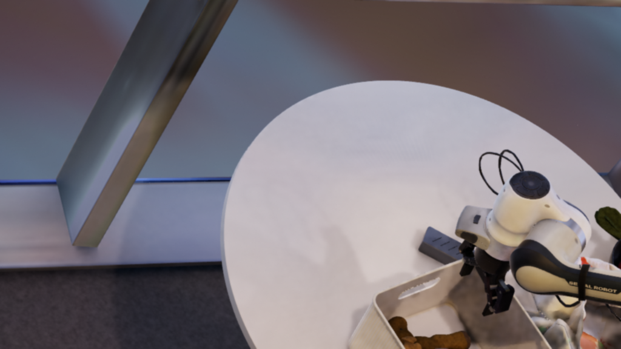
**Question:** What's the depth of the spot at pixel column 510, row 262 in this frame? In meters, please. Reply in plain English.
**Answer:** Looks like 4.06m.

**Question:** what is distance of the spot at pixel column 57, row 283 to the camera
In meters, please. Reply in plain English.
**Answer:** I'd say 5.17m.

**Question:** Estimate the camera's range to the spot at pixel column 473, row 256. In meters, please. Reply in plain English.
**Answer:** I'd say 4.33m.

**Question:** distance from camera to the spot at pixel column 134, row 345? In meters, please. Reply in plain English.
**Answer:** 5.15m, roughly.

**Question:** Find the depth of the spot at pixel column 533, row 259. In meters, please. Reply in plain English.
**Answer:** That's 4.02m.

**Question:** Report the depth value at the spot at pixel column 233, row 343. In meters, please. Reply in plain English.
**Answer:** 5.26m.

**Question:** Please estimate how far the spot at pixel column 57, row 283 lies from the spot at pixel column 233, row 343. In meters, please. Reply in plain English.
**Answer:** I get 0.42m.

